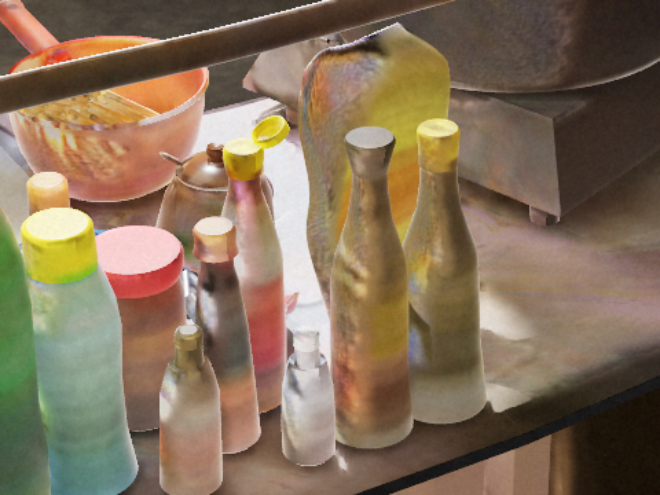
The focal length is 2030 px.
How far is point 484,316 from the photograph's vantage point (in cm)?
180.5

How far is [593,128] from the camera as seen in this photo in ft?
6.277

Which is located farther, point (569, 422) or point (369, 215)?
point (569, 422)

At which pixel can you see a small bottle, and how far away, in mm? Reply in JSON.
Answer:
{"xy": [183, 393], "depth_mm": 1536}

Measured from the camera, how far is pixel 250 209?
5.220 feet

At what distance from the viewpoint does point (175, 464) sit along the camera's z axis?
5.137 ft

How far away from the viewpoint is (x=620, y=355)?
5.737 ft

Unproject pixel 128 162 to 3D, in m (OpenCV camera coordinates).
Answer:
(-0.193, -0.081, 1.943)

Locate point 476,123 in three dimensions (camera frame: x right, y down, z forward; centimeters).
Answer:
(13.9, -11.8, 193.2)

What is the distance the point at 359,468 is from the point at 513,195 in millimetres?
406

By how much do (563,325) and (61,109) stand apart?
0.518 metres

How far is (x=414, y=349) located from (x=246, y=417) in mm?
146

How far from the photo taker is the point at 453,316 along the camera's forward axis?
5.307 ft

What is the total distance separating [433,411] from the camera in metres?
1.657

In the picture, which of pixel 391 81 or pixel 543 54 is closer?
pixel 391 81

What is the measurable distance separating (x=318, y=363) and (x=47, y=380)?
209 mm

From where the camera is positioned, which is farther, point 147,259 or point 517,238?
point 517,238

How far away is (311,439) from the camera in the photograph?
1597mm
